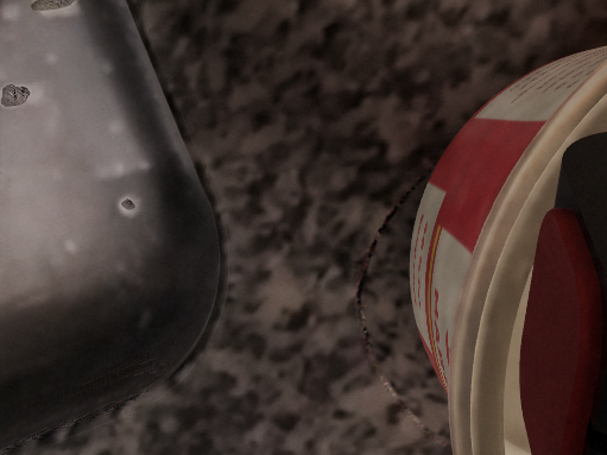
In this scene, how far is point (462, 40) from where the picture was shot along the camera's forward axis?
1.282 feet

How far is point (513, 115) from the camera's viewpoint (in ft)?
1.083

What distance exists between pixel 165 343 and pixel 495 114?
19.2cm

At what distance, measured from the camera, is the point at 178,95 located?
15.24 inches

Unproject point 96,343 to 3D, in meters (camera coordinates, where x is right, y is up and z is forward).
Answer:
(-0.095, -0.054, 0.508)

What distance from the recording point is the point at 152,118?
1.658 feet

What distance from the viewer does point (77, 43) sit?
0.504 meters

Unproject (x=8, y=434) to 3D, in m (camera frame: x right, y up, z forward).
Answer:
(-0.117, -0.082, 0.437)

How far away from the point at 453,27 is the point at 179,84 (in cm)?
9.7

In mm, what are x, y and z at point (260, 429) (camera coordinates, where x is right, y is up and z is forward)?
(-16, -73, 405)

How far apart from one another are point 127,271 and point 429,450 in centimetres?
17.9

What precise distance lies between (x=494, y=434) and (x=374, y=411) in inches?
7.07

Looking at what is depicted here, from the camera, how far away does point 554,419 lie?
0.476 feet

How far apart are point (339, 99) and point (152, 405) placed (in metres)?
0.129

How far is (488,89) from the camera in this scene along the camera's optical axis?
1.291 ft

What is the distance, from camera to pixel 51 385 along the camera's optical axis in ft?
1.610

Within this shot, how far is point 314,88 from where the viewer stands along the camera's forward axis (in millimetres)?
390
